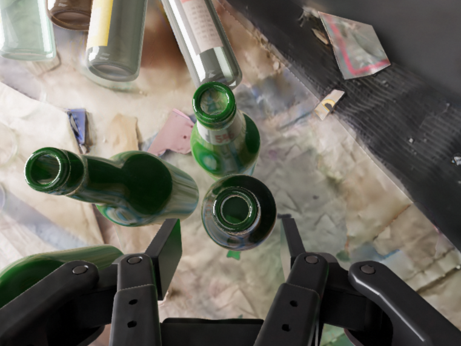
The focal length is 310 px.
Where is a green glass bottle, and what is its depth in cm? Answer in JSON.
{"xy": [214, 136], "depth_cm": 21.4}
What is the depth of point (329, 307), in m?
0.108
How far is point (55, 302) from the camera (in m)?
0.095
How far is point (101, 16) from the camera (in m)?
0.401
